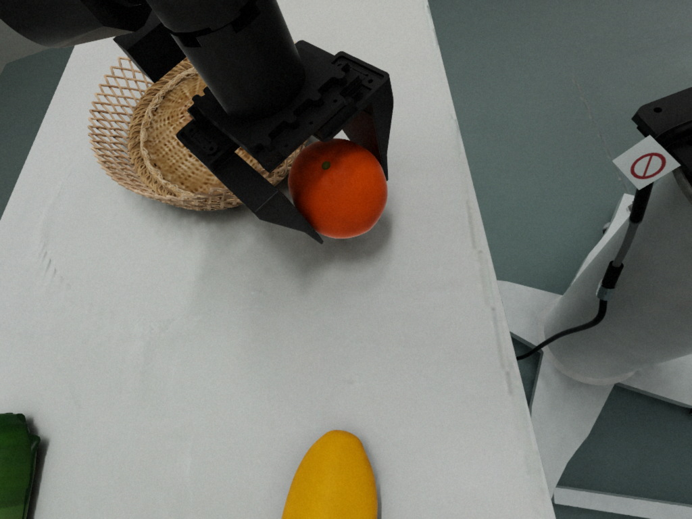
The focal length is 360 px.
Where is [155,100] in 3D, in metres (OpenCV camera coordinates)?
(-0.254, -0.212, 0.482)

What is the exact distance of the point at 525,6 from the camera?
1.450 m

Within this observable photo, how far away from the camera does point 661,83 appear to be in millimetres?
1156

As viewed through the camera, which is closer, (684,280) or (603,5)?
(684,280)

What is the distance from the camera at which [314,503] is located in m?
0.203

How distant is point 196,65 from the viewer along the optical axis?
191mm

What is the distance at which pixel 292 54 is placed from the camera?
204 mm

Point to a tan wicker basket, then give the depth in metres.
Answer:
(163, 119), 0.471 metres

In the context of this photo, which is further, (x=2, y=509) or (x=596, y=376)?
(x=596, y=376)

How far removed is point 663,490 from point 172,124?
3.779ft

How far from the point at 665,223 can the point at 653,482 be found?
0.744m

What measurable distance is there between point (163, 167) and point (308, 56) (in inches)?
11.01

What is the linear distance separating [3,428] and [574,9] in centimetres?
191.8

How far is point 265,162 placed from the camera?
211 mm

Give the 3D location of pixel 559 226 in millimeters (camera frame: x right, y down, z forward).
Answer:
(622, -97, 1053)

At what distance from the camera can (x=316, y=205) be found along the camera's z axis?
0.829 feet

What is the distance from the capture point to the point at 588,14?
4.427 ft

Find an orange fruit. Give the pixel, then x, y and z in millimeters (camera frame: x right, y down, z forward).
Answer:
(334, 209), at (-8, -35, 250)

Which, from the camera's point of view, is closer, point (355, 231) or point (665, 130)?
point (355, 231)
